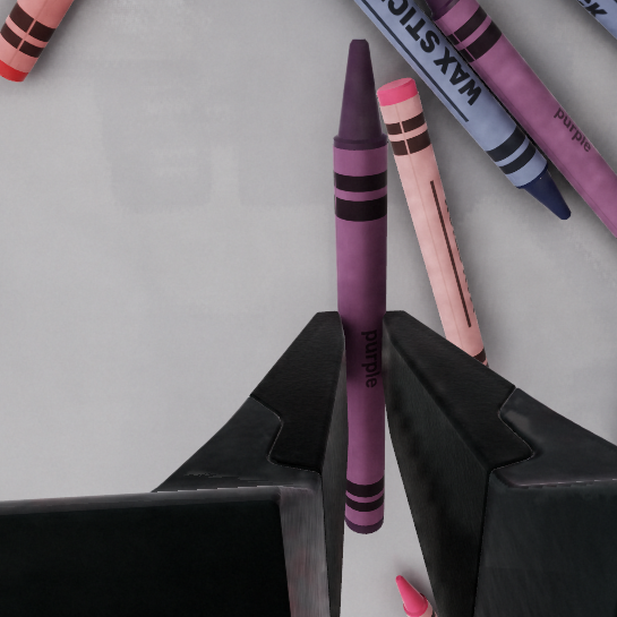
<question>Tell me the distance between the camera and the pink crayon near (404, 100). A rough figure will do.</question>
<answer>0.13 meters.</answer>
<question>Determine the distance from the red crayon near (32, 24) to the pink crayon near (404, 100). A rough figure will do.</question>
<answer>0.07 meters.</answer>
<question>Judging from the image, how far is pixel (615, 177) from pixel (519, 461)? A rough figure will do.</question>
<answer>0.10 meters.</answer>
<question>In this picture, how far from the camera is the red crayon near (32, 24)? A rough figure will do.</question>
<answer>0.12 meters.</answer>
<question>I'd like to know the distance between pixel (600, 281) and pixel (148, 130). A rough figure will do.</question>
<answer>0.11 meters.</answer>
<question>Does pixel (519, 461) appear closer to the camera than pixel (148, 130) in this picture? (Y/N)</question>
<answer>Y.</answer>
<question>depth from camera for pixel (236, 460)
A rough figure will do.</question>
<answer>0.06 meters.</answer>
